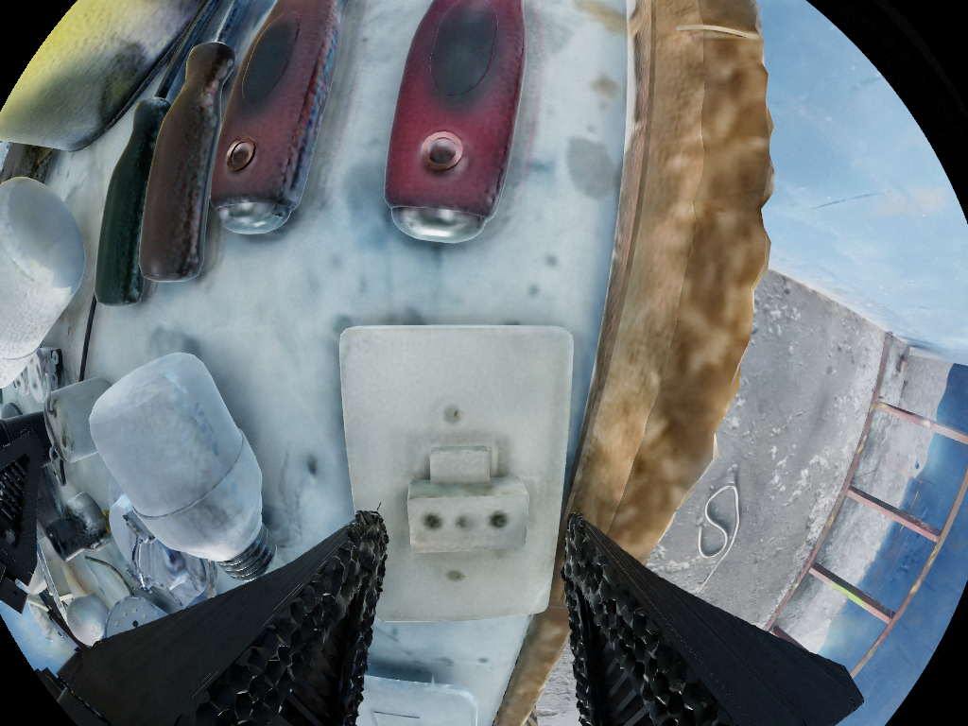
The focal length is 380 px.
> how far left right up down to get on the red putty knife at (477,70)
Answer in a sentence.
To center the red putty knife at (477,70) on the tool axis, the gripper moves 0.1 cm right and 11.9 cm up.
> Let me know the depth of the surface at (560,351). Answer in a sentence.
In this image, the depth of the surface at (560,351) is roughly 10.8 cm.
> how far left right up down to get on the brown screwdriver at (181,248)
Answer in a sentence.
Getting the TCP in line with the brown screwdriver at (181,248) takes 9.7 cm left and 7.8 cm up.
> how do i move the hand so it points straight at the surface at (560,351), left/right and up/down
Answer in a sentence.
For the TCP to aim directly at the surface at (560,351), the required in-plane correction is 2.5 cm right and 4.1 cm up.
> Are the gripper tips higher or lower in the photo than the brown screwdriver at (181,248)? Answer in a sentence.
In the photo, the gripper tips appear lower than the brown screwdriver at (181,248).
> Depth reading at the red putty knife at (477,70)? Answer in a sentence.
In camera coordinates, the red putty knife at (477,70) has a depth of 7.8 cm.
